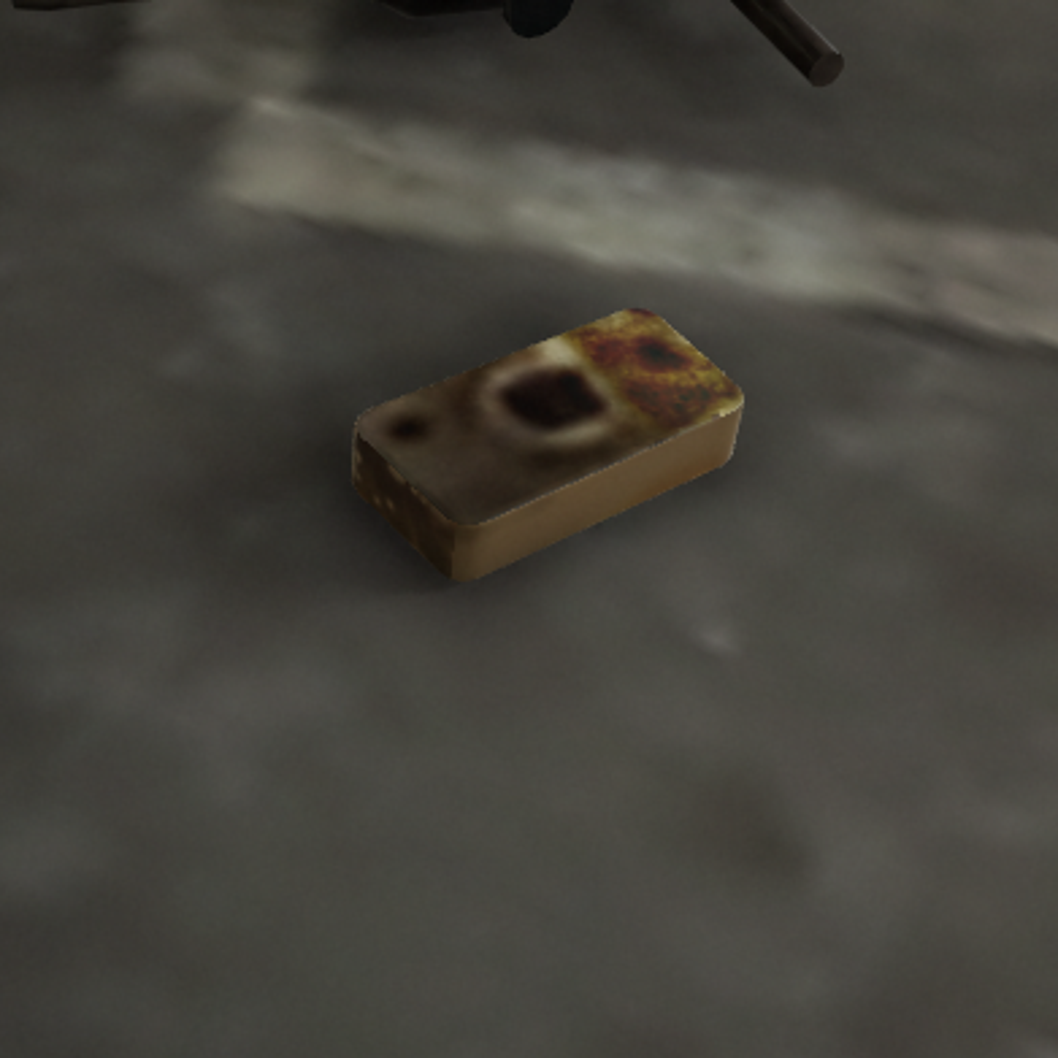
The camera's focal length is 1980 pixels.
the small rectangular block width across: 2 centimeters
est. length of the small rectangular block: 4 centimeters
